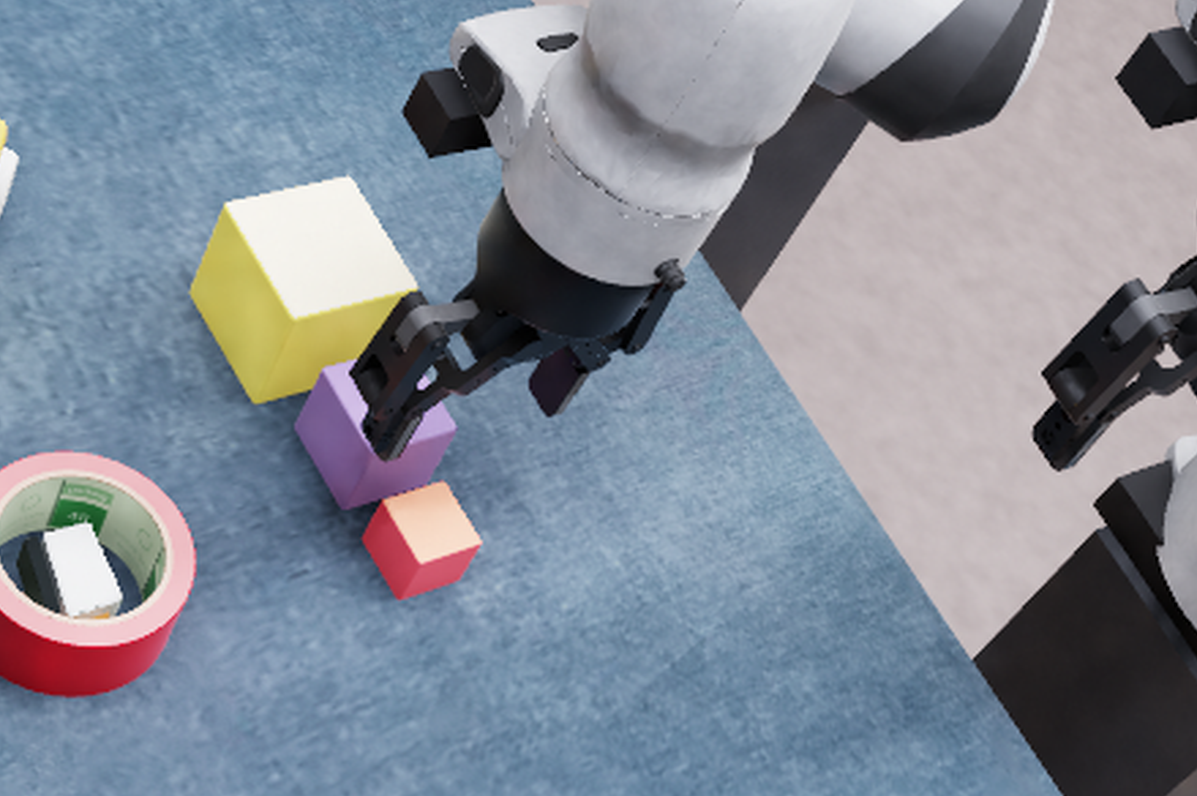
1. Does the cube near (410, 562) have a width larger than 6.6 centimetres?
no
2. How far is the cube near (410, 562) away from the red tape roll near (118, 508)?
approx 13.9 centimetres
